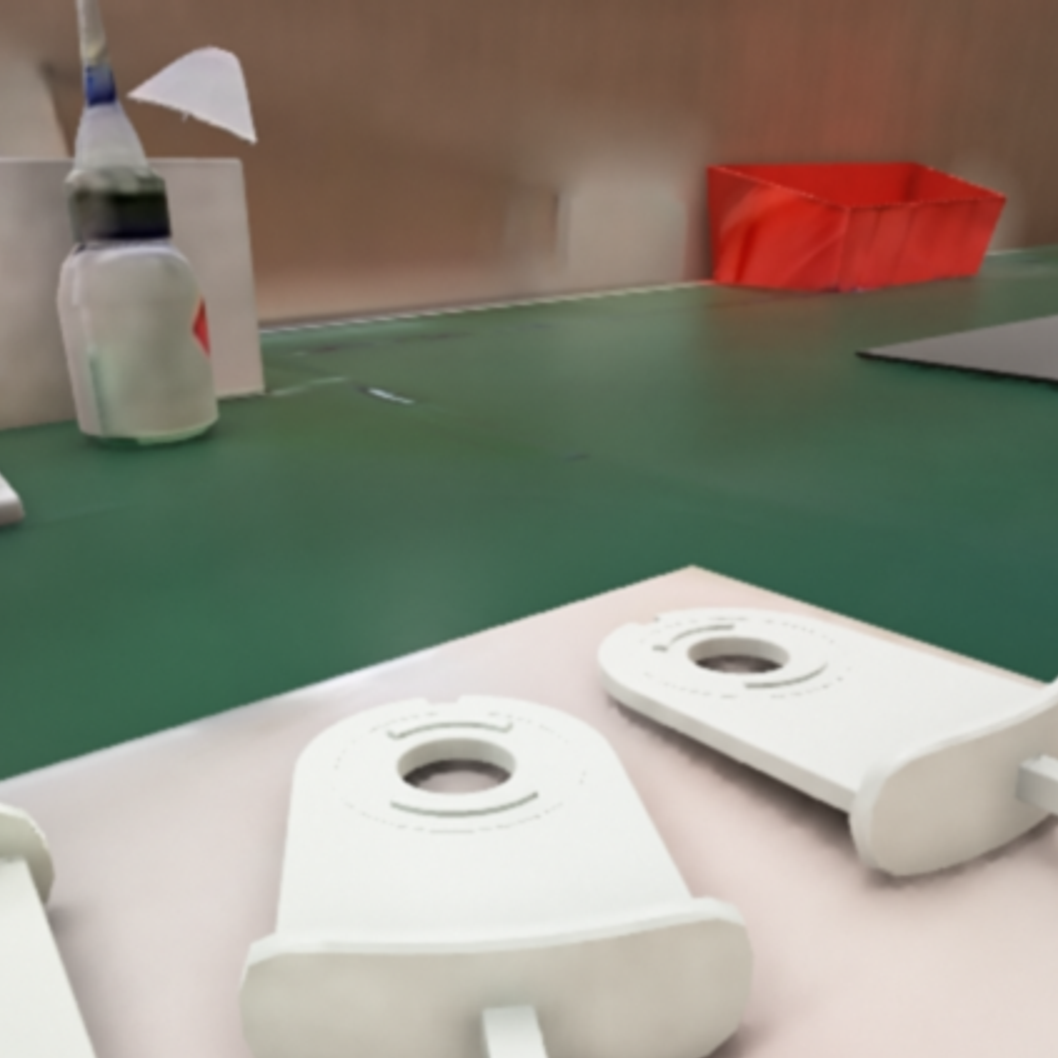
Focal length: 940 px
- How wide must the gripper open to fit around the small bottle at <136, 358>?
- Roughly 6 centimeters.
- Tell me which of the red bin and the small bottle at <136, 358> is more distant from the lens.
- The red bin.
